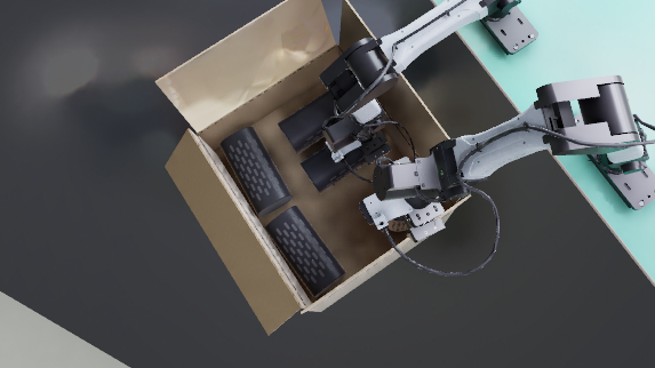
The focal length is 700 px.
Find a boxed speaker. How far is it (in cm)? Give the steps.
Pixel: (249, 173)
Edge pixels: (234, 132), (276, 208)
Apparent size = √((276 − 234)² + (208 − 132)²) = 87 px
Real size ≈ 21.5 cm
Depth = focal length × real size / apparent size = 700 × 21.5 / 87 = 173.0 cm
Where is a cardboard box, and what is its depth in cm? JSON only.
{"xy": [210, 96], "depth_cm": 159.0}
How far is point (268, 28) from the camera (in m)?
1.53
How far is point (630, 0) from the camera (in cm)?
137.7
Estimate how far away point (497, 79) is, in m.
1.34
